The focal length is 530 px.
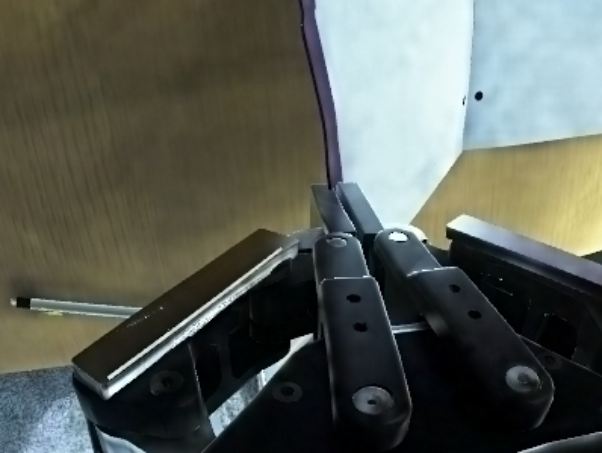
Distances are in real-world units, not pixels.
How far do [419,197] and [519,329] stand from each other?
18.0 cm

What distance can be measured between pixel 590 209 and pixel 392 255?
0.410 m

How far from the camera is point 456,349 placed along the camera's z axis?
9.1 cm

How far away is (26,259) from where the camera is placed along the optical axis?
1.102ft

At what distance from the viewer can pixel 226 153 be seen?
1.114 ft

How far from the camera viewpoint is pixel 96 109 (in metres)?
0.305

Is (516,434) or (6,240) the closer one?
(516,434)

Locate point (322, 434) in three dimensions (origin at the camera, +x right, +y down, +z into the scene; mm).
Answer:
(4, 32, 78)

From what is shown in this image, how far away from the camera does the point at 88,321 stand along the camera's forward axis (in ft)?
1.214

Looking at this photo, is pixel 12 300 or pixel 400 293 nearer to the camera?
pixel 400 293

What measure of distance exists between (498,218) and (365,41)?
272 mm

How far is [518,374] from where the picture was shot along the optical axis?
80 mm

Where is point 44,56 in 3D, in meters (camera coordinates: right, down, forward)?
(-0.154, -0.104, 0.282)

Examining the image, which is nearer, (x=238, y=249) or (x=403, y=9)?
(x=238, y=249)

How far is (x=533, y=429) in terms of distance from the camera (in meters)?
0.077

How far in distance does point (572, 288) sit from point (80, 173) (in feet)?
0.978

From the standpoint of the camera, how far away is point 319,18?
0.517ft
